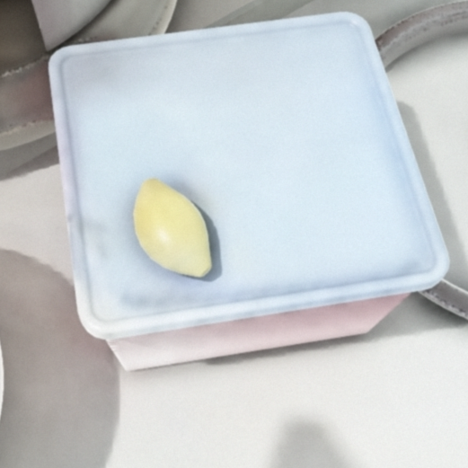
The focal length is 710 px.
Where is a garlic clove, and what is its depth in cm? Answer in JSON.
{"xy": [179, 251], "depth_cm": 19.8}
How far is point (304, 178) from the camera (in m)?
0.220
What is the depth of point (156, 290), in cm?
20.6
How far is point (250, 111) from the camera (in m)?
0.230
